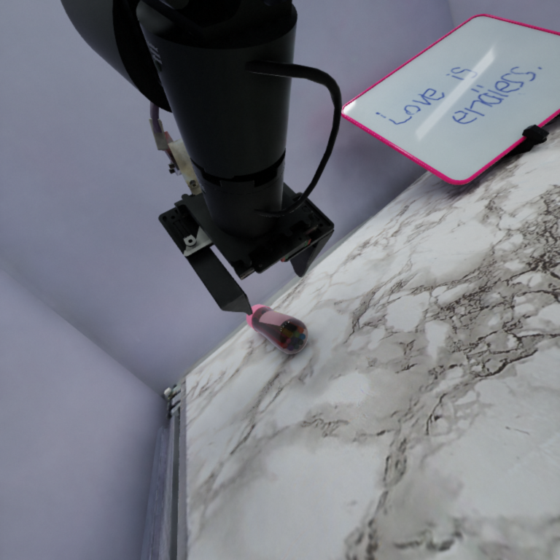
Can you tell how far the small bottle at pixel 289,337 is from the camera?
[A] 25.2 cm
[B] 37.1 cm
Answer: A
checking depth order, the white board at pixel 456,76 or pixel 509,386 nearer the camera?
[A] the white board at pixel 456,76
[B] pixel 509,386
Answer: B
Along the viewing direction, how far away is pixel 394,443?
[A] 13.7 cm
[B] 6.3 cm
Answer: A
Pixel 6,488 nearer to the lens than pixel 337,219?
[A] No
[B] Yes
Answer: B
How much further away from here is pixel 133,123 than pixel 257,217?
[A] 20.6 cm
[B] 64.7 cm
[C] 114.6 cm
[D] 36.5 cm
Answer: A
